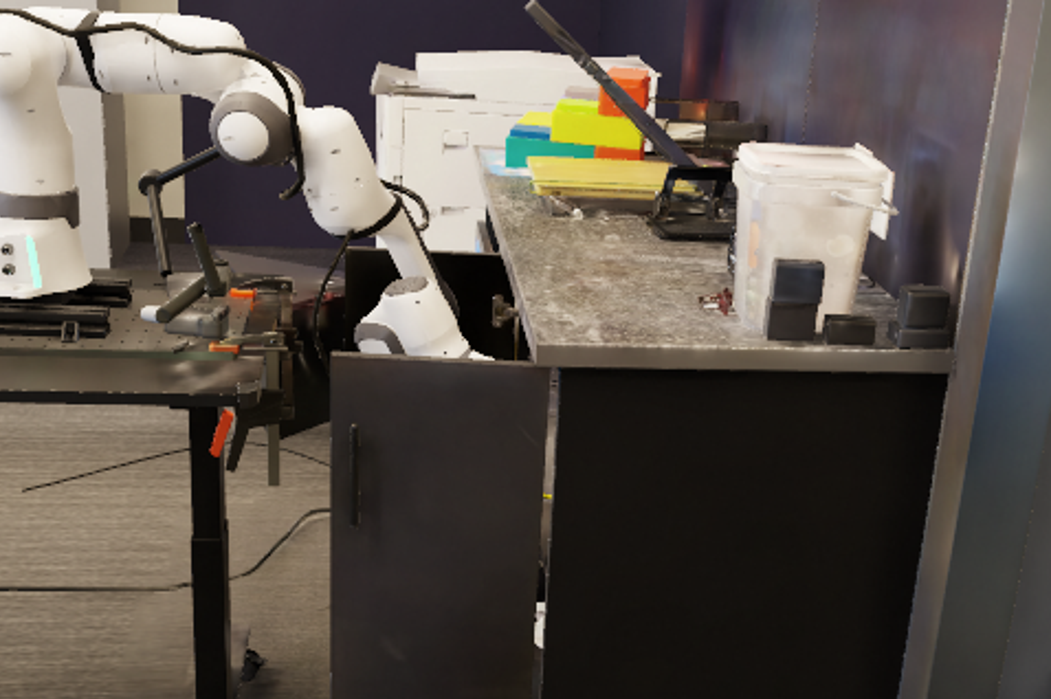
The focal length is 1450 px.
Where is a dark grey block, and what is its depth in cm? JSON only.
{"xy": [920, 315], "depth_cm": 209.7}
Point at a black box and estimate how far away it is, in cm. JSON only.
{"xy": [781, 326], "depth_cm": 209.1}
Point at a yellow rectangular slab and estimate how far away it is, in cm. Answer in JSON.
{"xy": [574, 194], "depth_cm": 273.0}
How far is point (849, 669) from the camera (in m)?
2.30
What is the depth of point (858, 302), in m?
2.33
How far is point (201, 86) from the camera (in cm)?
201.8
